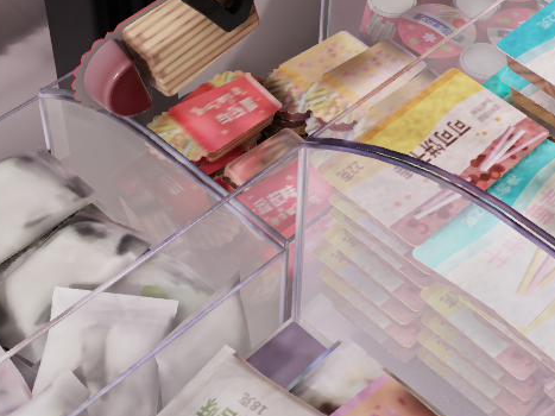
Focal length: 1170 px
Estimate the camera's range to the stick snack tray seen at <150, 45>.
61.7cm
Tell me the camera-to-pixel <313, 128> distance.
95.8cm
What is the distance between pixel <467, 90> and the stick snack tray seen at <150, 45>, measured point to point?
19.6cm
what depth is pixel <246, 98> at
95.0cm
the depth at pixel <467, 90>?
69.2cm
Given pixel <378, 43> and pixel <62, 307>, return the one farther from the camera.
Pixel <378, 43>
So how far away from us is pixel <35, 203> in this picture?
82.6cm
